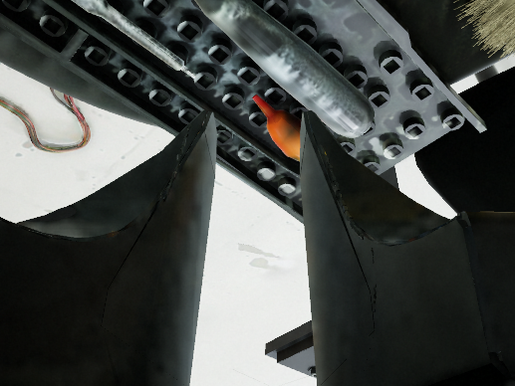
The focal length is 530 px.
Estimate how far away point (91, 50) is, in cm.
26.7
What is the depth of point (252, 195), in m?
1.055
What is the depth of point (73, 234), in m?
0.062
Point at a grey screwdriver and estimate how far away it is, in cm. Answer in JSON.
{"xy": [345, 106], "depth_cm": 26.2}
